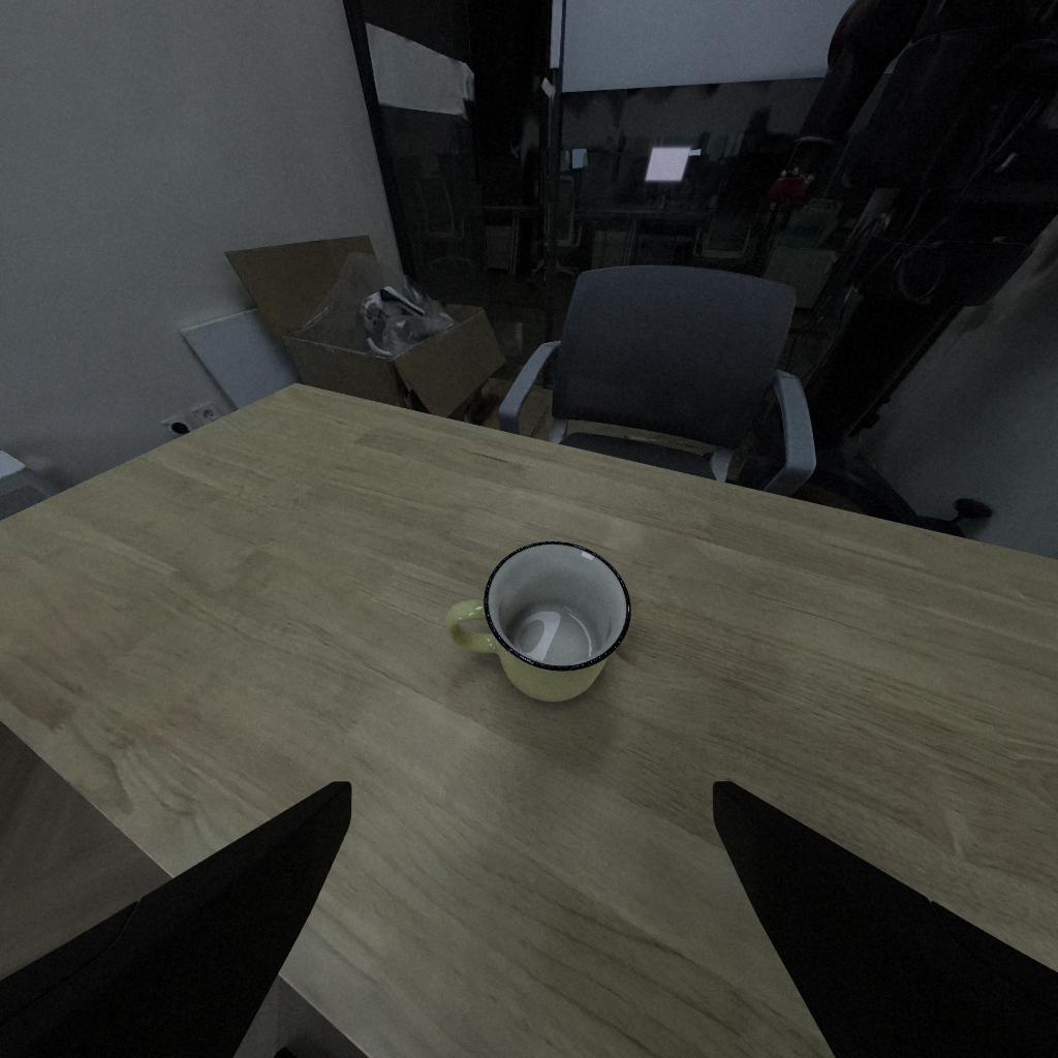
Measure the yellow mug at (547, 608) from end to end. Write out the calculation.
Actual span ~ 10.5 cm
Endpoints: (504, 669), (590, 550)
Span in the image = sqrt((590 - 504)**2 + (669 - 550)**2) = 147 px
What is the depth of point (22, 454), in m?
0.945
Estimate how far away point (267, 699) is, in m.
0.253
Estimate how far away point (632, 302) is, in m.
0.742
